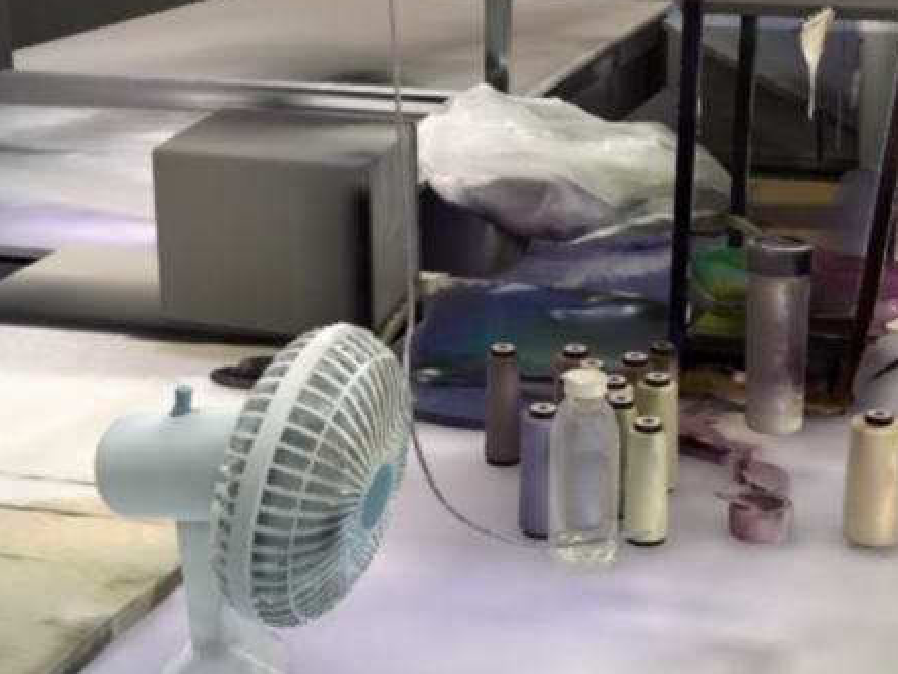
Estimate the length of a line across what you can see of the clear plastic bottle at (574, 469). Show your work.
True span: about 6.3 cm
Opposite edges: (549, 469), (618, 469)
Span in pixels = 618 - 549 = 69 px
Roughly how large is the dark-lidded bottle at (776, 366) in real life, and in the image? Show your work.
True span: about 18.2 cm
Opposite edges: (774, 435), (779, 277)
Span in pixels = sqrt((779 - 774)^2 + (435 - 277)^2) = 158 px
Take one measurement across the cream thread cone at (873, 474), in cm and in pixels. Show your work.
True span: about 13.1 cm
Opposite edges: (871, 547), (876, 409)
Span in pixels = sqrt((876 - 871)^2 + (547 - 409)^2) = 138 px
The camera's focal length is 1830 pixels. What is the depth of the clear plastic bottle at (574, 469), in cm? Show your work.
Distance = focal length * true span / span in pixels = 1830 * 6.3 / 69 = 167.1 cm
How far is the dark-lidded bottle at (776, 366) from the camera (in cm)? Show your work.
Distance = focal length * true span / span in pixels = 1830 * 18.2 / 158 = 210.8 cm
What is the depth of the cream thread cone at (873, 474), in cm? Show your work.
Distance = focal length * true span / span in pixels = 1830 * 13.1 / 138 = 173.7 cm
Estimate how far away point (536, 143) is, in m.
2.967
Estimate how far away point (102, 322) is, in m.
2.354
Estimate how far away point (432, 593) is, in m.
1.648
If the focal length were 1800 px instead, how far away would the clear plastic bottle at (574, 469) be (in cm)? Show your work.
Distance = focal length * true span / span in pixels = 1800 * 6.3 / 69 = 164.3 cm
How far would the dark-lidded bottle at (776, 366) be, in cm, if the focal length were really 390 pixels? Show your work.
Distance = focal length * true span / span in pixels = 390 * 18.2 / 158 = 44.9 cm
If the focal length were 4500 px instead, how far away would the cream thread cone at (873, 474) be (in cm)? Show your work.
Distance = focal length * true span / span in pixels = 4500 * 13.1 / 138 = 427.2 cm
